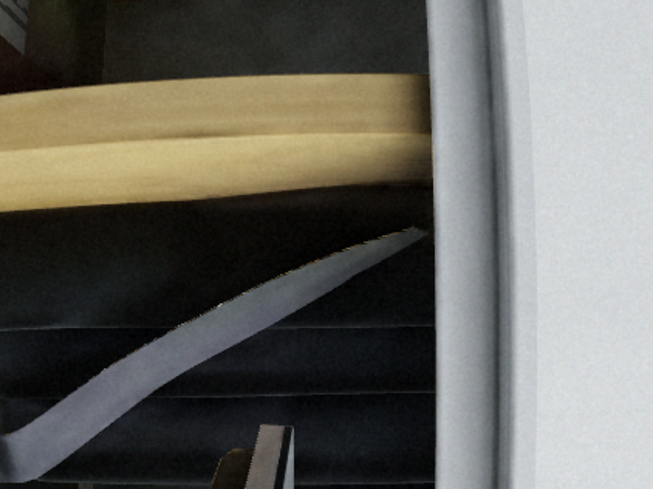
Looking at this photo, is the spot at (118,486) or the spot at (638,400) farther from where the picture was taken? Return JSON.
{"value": "spot at (118,486)"}
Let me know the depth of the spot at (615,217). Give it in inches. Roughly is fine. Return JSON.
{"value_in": 9}
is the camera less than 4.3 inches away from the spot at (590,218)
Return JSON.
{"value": false}
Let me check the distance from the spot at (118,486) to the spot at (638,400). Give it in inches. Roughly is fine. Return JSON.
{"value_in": 25}
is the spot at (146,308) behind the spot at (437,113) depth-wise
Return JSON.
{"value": true}
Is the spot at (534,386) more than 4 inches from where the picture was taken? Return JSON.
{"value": true}
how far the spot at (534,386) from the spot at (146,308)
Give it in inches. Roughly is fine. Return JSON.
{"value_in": 10}
